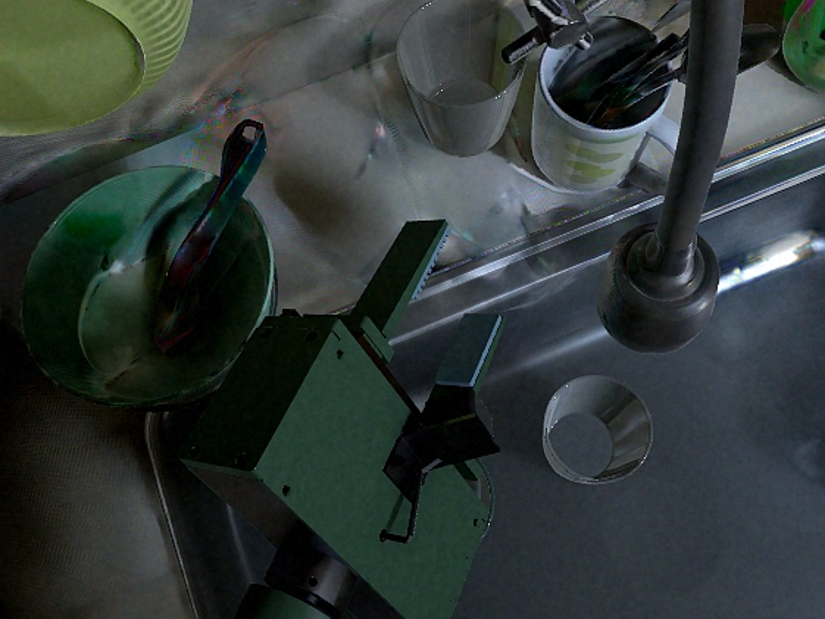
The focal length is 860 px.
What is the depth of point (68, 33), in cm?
32.7
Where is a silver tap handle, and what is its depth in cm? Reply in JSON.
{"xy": [558, 18], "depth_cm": 38.2}
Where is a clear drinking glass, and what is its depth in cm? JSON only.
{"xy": [591, 443], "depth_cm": 65.7}
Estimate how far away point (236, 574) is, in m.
0.546
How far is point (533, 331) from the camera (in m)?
0.671
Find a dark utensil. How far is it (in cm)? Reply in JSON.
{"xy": [180, 303], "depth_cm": 55.2}
